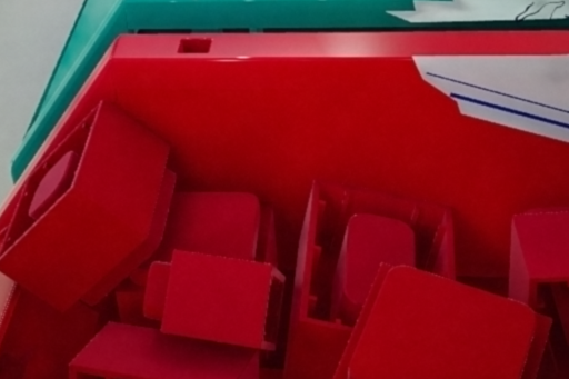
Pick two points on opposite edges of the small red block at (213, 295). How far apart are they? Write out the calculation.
True size: about 1.5 cm
Edges: (207, 339), (220, 256)
Apparent size = sqrt((220 - 207)^2 + (339 - 256)^2) = 84 px
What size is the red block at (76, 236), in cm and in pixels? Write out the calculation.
True size: about 4.3 cm
Edges: (35, 294), (150, 132)
Apparent size = sqrt((150 - 35)^2 + (294 - 132)^2) = 199 px
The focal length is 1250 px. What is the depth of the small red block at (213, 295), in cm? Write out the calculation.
Depth = focal length * true size / apparent size = 1250 * 1.5 / 84 = 22.3 cm
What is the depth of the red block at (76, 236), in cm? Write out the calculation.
Depth = focal length * true size / apparent size = 1250 * 4.3 / 199 = 27.0 cm
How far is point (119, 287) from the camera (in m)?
0.266
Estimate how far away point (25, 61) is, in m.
0.433
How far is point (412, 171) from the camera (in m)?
0.273
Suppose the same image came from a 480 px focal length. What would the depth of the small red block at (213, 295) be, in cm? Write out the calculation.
Depth = focal length * true size / apparent size = 480 * 1.5 / 84 = 8.6 cm
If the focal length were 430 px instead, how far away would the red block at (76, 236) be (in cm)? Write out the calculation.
Depth = focal length * true size / apparent size = 430 * 4.3 / 199 = 9.3 cm
